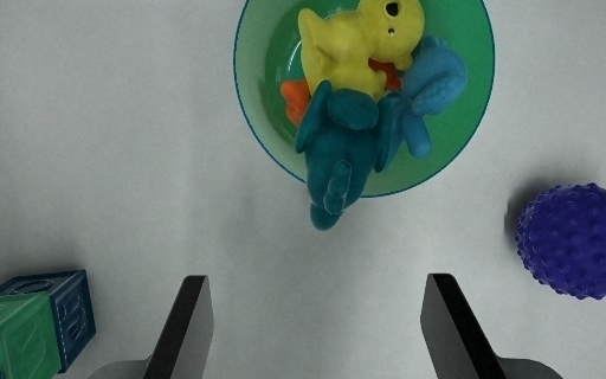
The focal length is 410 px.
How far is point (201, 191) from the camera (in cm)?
31.8
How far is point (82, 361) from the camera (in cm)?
32.7
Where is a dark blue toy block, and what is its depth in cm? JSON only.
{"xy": [69, 310], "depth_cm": 28.8}
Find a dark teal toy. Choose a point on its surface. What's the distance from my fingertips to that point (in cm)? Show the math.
Where the fingertips would meet: pixel (317, 289), depth: about 12.3 cm
Dark teal toy: pixel (349, 141), depth: about 21.6 cm
Forward = object depth - fingertip depth = 21.6 - 12.3 = 9.3 cm
Right of the fingertips: about 2.0 cm
Down from the fingertips: about -5.5 cm
Total distance = sqrt(forward^2 + right^2 + down^2) = sqrt(9.3^2 + 2.0^2 + (-5.5)^2) = 11.0 cm
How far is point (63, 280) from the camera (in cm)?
30.1
